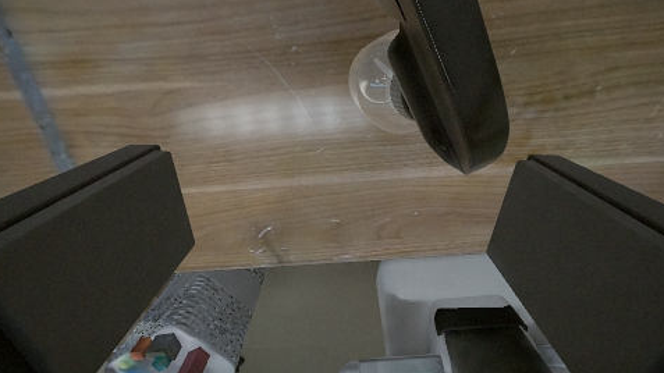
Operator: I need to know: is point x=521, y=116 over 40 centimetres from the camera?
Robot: no
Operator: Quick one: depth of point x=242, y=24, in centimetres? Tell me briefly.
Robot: The depth of point x=242, y=24 is 23.0 centimetres.
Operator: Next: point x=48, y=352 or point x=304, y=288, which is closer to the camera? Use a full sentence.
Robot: Between point x=48, y=352 and point x=304, y=288, the one more in the foreground is point x=48, y=352.
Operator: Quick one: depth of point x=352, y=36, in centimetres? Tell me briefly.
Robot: The distance between the lens and point x=352, y=36 is 23.4 centimetres.
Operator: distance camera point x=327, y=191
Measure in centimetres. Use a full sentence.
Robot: The distance from the camera to point x=327, y=191 comes out to 29.3 centimetres.
